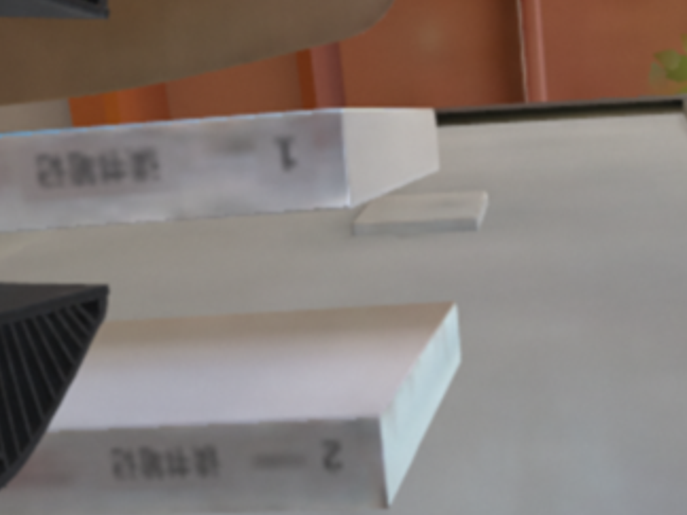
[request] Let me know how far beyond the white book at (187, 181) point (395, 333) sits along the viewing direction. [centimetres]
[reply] 11.5
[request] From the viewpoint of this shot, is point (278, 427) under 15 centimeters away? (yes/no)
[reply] No
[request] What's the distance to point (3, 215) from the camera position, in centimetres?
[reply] 27.4
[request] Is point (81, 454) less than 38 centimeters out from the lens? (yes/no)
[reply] Yes
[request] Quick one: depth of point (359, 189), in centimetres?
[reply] 26.6
